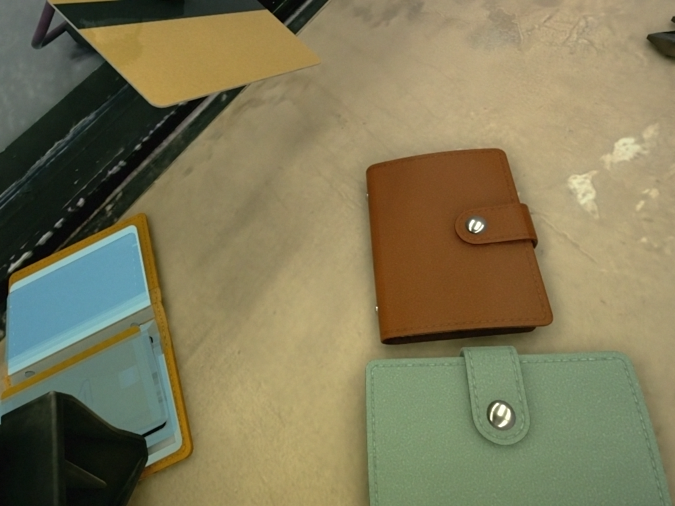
Please tell me the depth of the brown card holder at (435, 209) as seen from the camera. Tell me briefly.
Maybe 0.216 m.
Please tell me the depth of the surface at (613, 402) as seen from the camera. Tell me briefly.
Maybe 0.152 m.
Please tell me the depth of the surface at (380, 371) as seen from the camera. Tell me briefly.
Maybe 0.175 m.
Please tell me the depth of the surface at (190, 172) as seen from the camera. Tell me briefly.
Maybe 0.291 m.
Please tell me the depth of the surface at (337, 333) as seen from the camera. Tell me briefly.
Maybe 0.216 m.
Please tell me the depth of the surface at (609, 329) as seen from the camera. Tell me briefly.
Maybe 0.190 m.
Looking at this photo, what's the depth of the surface at (42, 402)? Tell me briefly.
Around 0.137 m.
